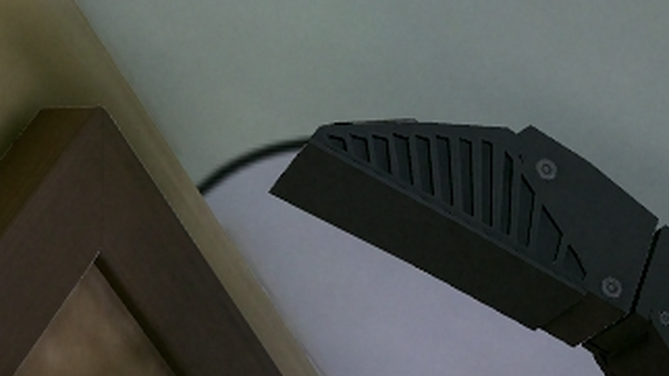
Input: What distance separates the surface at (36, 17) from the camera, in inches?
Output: Approx. 14.8 inches
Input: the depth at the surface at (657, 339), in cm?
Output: Approx. 32.0 centimetres
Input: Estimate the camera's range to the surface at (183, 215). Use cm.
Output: Approx. 41.8 centimetres
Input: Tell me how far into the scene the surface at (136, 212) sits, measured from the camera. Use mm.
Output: Approx. 374 millimetres
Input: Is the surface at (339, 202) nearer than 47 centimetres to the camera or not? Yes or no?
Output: Yes
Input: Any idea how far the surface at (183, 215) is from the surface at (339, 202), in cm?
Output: Approx. 10.2 centimetres
